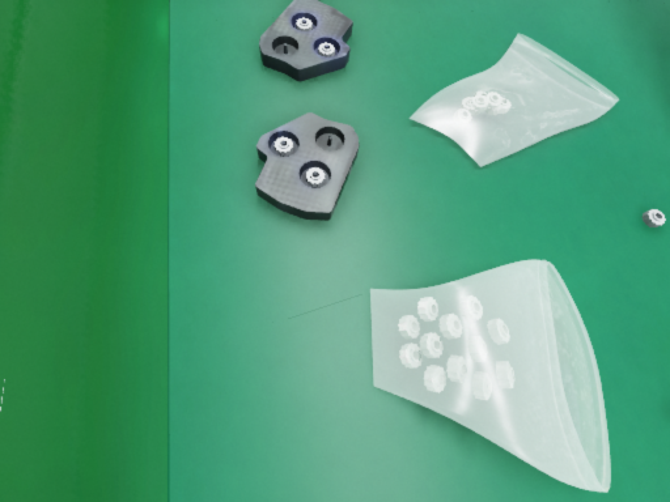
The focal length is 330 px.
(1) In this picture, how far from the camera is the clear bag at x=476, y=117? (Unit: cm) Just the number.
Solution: 15.5
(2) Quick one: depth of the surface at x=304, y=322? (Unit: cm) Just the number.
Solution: 12.5
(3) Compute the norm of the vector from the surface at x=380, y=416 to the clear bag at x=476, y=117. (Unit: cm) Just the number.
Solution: 13.6
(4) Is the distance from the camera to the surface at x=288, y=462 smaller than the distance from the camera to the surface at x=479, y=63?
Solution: Yes
